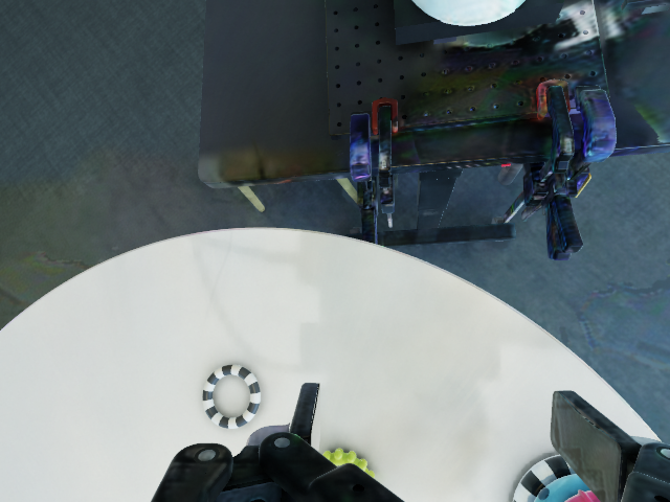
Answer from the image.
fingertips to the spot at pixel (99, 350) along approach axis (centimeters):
25.9
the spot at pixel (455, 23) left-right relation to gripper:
right
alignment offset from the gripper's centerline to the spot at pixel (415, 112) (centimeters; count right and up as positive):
[4.3, 18.7]
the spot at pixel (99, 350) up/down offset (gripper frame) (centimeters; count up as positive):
-8.0
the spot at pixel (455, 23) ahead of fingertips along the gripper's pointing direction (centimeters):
29.0
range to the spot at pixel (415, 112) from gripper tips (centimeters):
37.3
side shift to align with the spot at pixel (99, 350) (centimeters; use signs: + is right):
-30.7
